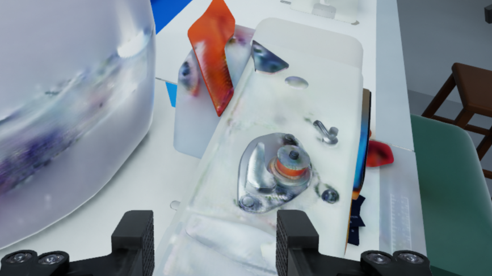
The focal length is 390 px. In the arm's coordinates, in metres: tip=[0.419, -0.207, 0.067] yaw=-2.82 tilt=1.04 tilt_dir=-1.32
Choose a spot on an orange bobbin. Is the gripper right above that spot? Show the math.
Orange bobbin: pixel (294, 166)
Spot straight below the gripper: below the picture
Gap right in the picture ~ 0.058 m
Gap up in the picture ~ 0.104 m
Picture right, in the arm's axes = (cos(yaw), sin(yaw)) = (cos(-2.82), sin(-2.82)) = (-0.949, -0.316)
Picture up, in the arm's axes = (-sin(yaw), cos(yaw)) = (0.316, -0.949)
Move = gap right * picture right + gap up * picture up = 0.058 * (-0.949, -0.316) + 0.104 * (0.316, -0.949) = (-0.022, -0.117) m
Goal = tip + move = (0.419, -0.207) + (-0.022, -0.117) = (0.397, -0.324) m
Length of the move = sqrt((-0.022)**2 + (-0.117)**2) = 0.119 m
Lined up (within 0.02 m)? 0.119 >= 0.02, so no
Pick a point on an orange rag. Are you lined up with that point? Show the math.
Orange rag: pixel (213, 39)
Spot straight below the gripper: below the picture
Gap right in the picture ~ 0.009 m
Gap up in the picture ~ 0.278 m
Picture right, in the arm's axes = (cos(yaw), sin(yaw)) = (cos(-2.82), sin(-2.82)) = (-0.949, -0.316)
Picture up, in the arm's axes = (-sin(yaw), cos(yaw)) = (0.316, -0.949)
Move = gap right * picture right + gap up * picture up = 0.009 * (-0.949, -0.316) + 0.278 * (0.316, -0.949) = (0.079, -0.267) m
Goal = tip + move = (0.419, -0.207) + (0.079, -0.267) = (0.498, -0.474) m
Length of the move = sqrt(0.079**2 + (-0.267)**2) = 0.278 m
Lined up (within 0.02 m)? 0.278 >= 0.02, so no
